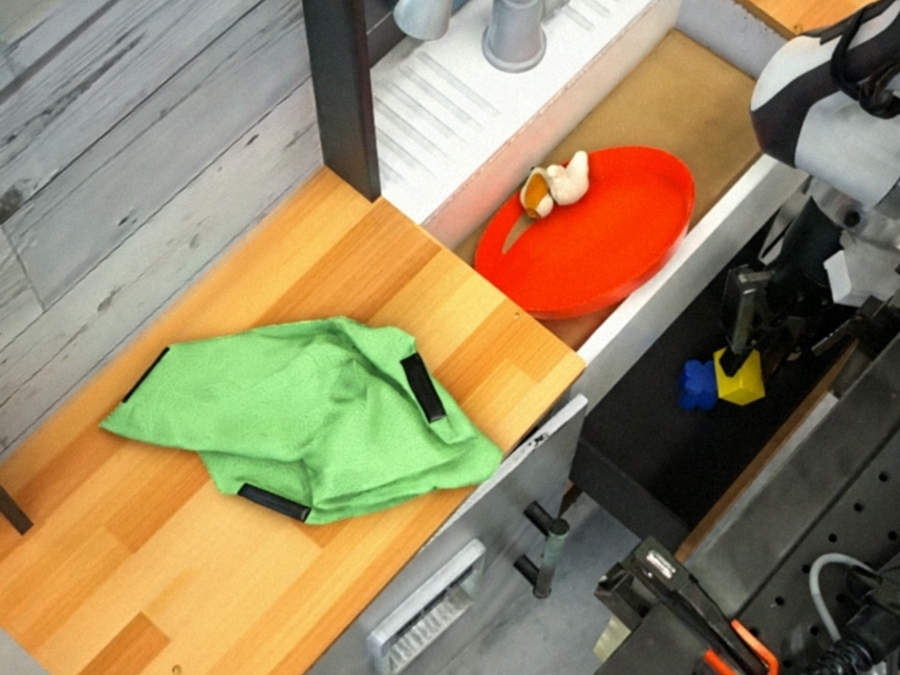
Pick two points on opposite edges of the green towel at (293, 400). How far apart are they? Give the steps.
Real size ≈ 14.8 cm
Edges: (278, 324), (318, 524)
Apparent size = √((318 - 278)² + (524 - 324)²) = 204 px
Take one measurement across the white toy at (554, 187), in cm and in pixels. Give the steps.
Real size ≈ 5.7 cm
Edges: (520, 199), (587, 176)
Apparent size = √((587 - 520)² + (199 - 176)²) = 71 px
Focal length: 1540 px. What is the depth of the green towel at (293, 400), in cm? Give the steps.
Distance = focal length · real size / apparent size = 1540 · 14.8 / 204 = 111.7 cm
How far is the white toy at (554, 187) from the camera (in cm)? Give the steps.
Distance = focal length · real size / apparent size = 1540 · 5.7 / 71 = 123.6 cm
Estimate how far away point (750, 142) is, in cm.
128.6
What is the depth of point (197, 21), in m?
0.890
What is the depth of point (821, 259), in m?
1.224
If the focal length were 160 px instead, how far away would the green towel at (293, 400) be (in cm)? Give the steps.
Distance = focal length · real size / apparent size = 160 · 14.8 / 204 = 11.6 cm
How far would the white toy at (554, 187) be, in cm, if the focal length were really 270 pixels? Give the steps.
Distance = focal length · real size / apparent size = 270 · 5.7 / 71 = 21.7 cm
